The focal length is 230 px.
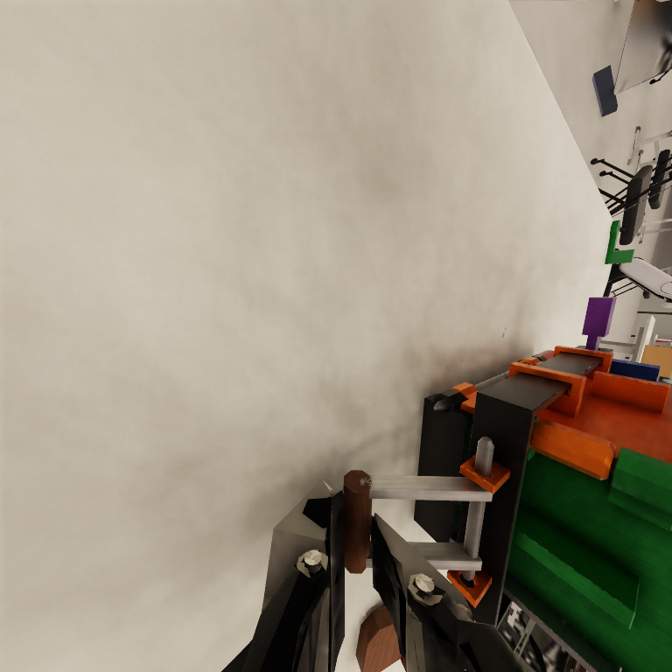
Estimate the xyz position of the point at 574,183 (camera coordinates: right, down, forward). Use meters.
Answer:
(0.276, -0.177, 0.261)

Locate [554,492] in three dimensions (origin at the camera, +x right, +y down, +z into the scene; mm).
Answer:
(103, 73, 106)

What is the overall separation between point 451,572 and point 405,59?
0.816 feet

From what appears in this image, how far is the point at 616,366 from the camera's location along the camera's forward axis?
7.33 inches

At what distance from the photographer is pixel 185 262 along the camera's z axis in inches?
2.78

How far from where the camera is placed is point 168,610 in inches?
3.32

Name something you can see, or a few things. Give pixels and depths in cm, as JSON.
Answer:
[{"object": "purple bar", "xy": [594, 314], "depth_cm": 20.1}, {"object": "green l-shaped bracket", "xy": [628, 254], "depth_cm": 40.3}]

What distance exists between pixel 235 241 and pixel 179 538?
10.9 centimetres

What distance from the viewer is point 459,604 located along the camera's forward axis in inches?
2.57

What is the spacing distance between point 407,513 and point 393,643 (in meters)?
0.084

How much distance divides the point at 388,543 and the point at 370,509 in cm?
1.5

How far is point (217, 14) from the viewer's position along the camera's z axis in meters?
0.065

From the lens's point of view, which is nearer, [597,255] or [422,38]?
[422,38]

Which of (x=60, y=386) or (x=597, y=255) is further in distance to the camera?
(x=597, y=255)

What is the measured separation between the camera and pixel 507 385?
0.393 ft

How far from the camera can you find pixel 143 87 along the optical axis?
6.0 cm

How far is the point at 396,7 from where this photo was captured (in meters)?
0.097

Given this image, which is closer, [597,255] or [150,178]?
[150,178]
